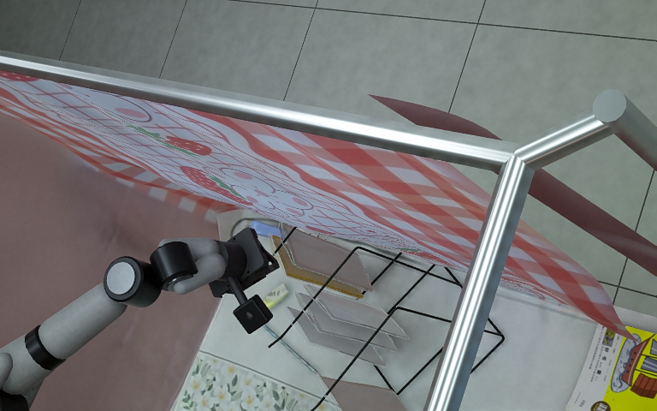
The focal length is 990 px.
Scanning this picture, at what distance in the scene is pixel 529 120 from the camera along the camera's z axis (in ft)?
8.354

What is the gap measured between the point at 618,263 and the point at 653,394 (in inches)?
35.62

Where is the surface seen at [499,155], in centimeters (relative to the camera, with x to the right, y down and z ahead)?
(11.4, -3.3, 66.1)

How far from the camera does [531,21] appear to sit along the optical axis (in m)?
2.620

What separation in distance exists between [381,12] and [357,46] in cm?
12.2

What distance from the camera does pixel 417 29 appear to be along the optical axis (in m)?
2.839

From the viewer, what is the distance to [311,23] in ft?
10.139

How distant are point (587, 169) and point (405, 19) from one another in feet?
2.505

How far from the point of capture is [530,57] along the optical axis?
259.3 centimetres

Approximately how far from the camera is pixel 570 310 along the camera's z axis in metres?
1.559

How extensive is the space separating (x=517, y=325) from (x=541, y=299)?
2.29 inches

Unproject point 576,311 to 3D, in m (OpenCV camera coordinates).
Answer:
(0.387, 0.165, 1.553)

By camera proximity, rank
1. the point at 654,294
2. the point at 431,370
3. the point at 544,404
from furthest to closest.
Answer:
the point at 654,294 > the point at 431,370 > the point at 544,404

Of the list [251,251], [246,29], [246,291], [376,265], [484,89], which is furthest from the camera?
[246,29]

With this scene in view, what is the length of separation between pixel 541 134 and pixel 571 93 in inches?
75.61

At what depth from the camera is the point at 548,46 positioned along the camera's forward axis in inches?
101.17

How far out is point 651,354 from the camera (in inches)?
57.24

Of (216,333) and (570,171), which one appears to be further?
(570,171)

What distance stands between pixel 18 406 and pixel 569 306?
33.13 inches

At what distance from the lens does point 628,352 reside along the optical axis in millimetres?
1475

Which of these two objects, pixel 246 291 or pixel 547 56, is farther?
pixel 547 56

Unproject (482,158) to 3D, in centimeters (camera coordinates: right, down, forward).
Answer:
(10.4, -3.1, 66.9)

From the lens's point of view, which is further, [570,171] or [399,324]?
[570,171]
